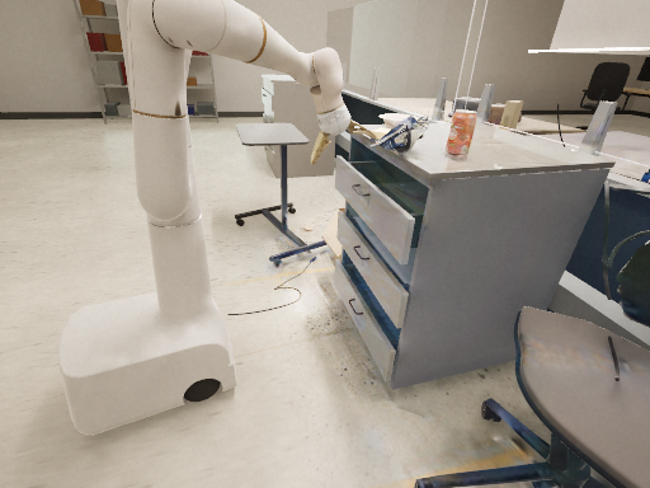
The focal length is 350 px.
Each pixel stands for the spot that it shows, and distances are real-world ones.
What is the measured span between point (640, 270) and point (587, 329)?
241mm

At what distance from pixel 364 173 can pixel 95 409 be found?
121.8 centimetres

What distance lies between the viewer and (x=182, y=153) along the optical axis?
0.807 metres

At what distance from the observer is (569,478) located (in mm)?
913

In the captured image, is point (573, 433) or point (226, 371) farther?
point (226, 371)

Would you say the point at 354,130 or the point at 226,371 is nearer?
the point at 354,130

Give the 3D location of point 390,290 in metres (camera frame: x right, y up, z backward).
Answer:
(0.210, -0.149, -1.122)

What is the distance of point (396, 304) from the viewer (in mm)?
1088

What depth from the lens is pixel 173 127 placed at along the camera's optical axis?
0.764m

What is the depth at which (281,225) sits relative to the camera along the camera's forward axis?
2.325 metres

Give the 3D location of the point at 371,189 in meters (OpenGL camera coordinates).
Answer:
(0.150, 0.174, -1.128)

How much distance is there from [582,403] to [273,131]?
1953mm

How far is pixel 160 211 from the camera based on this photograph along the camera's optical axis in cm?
84.0

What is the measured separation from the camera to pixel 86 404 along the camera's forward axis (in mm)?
1025

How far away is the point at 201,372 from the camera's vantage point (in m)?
1.170

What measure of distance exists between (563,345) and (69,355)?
143.0cm

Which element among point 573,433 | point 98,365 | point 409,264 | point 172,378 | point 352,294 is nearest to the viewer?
point 573,433
